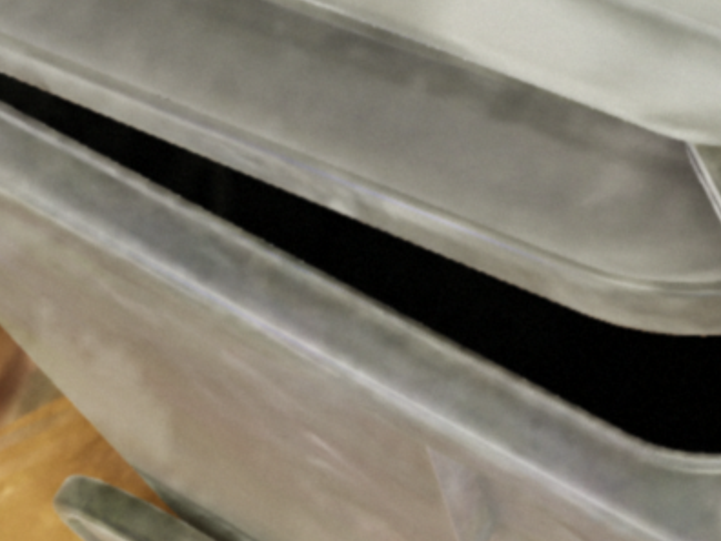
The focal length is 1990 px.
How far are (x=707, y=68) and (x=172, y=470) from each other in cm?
77.2

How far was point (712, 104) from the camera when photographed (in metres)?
0.38

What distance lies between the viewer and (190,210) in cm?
57.0

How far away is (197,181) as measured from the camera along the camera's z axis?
127.1 cm

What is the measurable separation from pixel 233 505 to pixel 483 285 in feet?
1.43

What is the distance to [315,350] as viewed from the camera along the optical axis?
555mm

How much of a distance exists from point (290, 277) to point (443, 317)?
36.17 inches

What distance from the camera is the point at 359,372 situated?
0.55 meters

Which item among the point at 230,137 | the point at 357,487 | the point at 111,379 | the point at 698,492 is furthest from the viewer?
the point at 111,379

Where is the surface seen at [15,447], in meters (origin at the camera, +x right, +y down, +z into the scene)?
(-0.259, 0.133, 1.497)

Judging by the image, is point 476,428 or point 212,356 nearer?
point 476,428

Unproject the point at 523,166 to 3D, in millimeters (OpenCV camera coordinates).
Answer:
(35, -22, 423)

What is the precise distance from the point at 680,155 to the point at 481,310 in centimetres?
106.6

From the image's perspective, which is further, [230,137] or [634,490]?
[634,490]

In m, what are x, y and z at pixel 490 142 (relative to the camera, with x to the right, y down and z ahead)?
(0.028, -0.028, 0.429)

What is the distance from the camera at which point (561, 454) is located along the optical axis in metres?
0.53

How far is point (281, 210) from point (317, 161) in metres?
0.97

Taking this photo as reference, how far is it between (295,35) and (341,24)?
0.038 ft

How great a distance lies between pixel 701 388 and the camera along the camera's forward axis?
1.43m

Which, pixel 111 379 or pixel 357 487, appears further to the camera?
pixel 111 379

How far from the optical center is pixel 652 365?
56.69 inches

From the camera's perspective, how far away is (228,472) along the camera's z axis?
3.270ft

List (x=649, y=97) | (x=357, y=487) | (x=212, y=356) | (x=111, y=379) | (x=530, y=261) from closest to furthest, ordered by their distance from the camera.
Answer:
(x=649, y=97), (x=530, y=261), (x=212, y=356), (x=357, y=487), (x=111, y=379)
